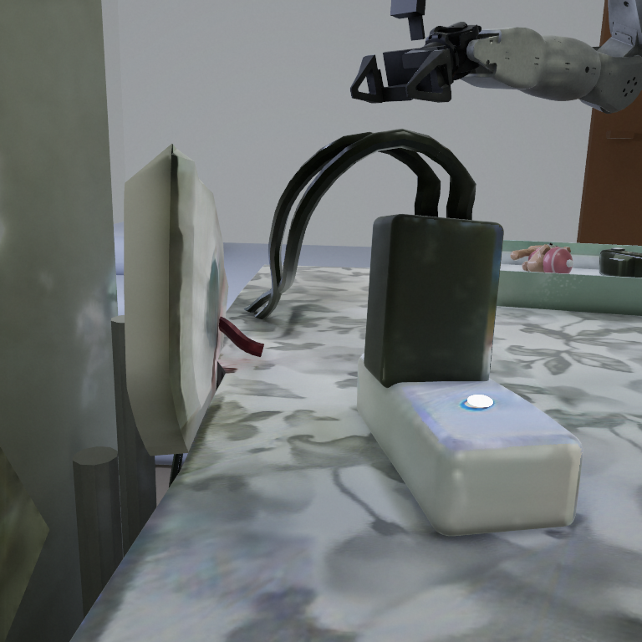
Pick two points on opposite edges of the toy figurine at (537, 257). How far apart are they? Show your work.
Physical span ≈ 6.8 cm
Edges: (510, 256), (572, 259)
Apparent span = sqrt((572 - 510)^2 + (259 - 256)^2) = 62 px
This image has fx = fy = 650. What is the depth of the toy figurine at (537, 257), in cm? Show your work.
Depth = focal length * physical span / apparent span = 650 * 6.8 / 62 = 71.3 cm
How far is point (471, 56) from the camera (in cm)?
98.2
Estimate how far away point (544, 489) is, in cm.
20.6
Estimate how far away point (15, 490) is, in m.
0.279
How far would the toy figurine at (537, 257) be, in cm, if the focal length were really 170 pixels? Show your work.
Depth = focal length * physical span / apparent span = 170 * 6.8 / 62 = 18.6 cm
